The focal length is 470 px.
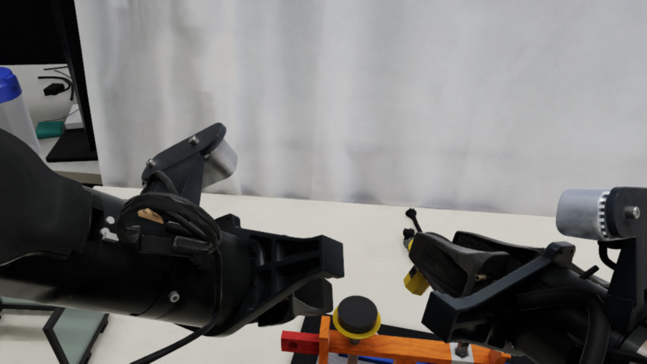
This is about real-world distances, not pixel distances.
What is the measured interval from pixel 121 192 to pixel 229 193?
0.195 metres

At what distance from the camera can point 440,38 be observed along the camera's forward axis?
66.9 cm

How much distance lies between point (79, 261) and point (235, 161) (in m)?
0.117

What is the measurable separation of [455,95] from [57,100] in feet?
3.156

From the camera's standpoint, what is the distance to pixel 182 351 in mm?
583

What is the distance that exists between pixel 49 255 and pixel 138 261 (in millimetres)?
40

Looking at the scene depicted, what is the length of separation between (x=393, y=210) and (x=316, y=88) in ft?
0.835

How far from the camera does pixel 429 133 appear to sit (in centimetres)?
75.5

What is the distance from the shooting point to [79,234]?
20.2cm

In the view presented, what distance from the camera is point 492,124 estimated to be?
740 mm

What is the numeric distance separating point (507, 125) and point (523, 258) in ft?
1.529

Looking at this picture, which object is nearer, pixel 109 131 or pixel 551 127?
pixel 551 127

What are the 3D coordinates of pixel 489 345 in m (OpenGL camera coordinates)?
(0.094, -0.093, -0.266)

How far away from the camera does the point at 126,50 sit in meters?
0.715

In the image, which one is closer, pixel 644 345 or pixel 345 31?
pixel 644 345

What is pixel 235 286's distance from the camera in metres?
0.266

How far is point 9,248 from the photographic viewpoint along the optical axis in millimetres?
177

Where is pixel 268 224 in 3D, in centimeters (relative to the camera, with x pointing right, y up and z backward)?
(-9.1, -7.1, -78.6)

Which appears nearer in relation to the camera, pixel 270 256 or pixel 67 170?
pixel 270 256

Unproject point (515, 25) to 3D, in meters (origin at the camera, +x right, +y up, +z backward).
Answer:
(0.266, 0.217, -0.653)

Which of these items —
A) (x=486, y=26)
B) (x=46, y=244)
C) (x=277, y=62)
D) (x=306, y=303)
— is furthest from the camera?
(x=277, y=62)

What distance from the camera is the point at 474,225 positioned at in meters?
0.794

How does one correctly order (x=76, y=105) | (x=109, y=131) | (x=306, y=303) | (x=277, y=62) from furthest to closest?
(x=76, y=105), (x=109, y=131), (x=277, y=62), (x=306, y=303)
